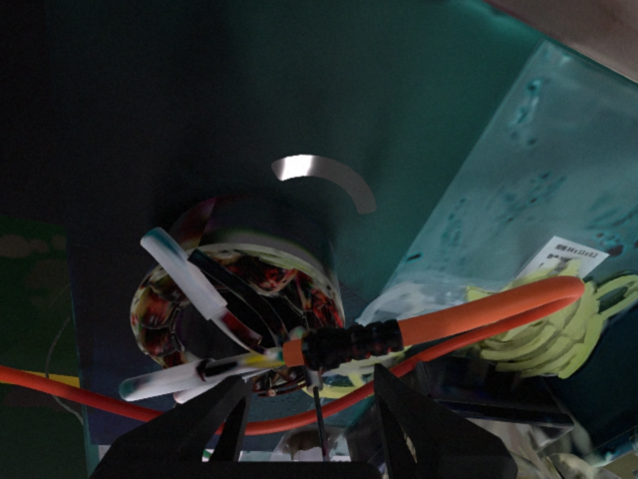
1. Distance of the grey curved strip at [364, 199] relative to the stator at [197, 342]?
13.9 centimeters.
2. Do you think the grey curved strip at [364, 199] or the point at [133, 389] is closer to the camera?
The point at [133, 389].
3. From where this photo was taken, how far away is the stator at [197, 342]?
20.4 centimeters.
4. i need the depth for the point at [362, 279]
26.1 centimeters.
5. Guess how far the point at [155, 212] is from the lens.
21.4 centimeters.
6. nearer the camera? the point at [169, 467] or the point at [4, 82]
The point at [169, 467].
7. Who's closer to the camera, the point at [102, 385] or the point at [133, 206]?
The point at [133, 206].
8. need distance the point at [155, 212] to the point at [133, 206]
1.3 centimeters.
